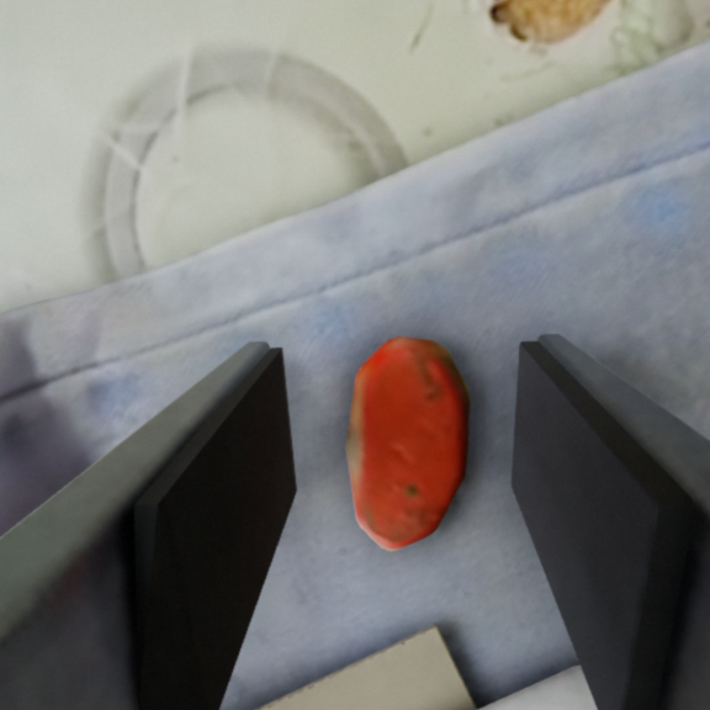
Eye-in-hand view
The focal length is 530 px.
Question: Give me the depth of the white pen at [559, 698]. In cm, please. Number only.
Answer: 9.6

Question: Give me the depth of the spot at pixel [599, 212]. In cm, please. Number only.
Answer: 9.8

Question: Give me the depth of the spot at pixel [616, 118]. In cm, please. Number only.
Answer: 9.6

